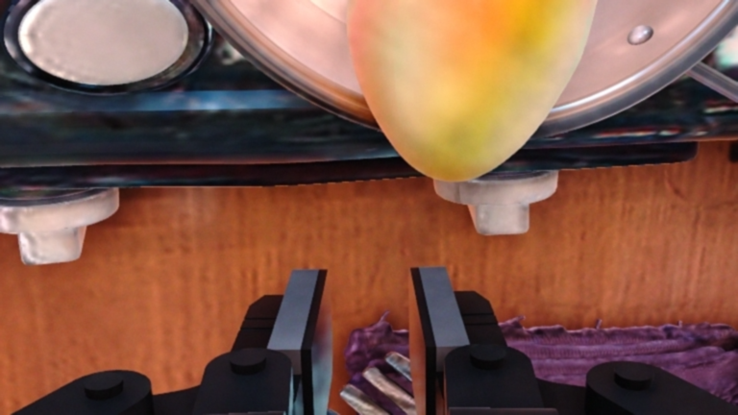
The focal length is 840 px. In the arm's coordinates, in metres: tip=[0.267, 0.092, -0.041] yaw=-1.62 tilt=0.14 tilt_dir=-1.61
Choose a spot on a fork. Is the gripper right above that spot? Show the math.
Fork: pixel (399, 392)
Where the gripper would land: (341, 245)
Error right in the picture ≈ 0.011 m
Error up in the picture ≈ -0.032 m
Picture right, in the arm's axes = (cos(yaw), sin(yaw)) = (cos(-1.62), sin(-1.62)) = (-0.049, -0.999)
Picture up, in the arm's axes = (-sin(yaw), cos(yaw)) = (0.999, -0.049)
Move = error right × picture right + error up × picture up = 0.011 × (-0.049, -0.999) + (-0.032) × (0.999, -0.049) = (-0.033, -0.009) m
Target = tip + move = (0.267, 0.092) + (-0.033, -0.009) = (0.234, 0.083) m
Length of the move = √((-0.033)² + (-0.009)²) = 0.034 m
Lined up (within 0.02 m)? 0.034 ≥ 0.02, so no
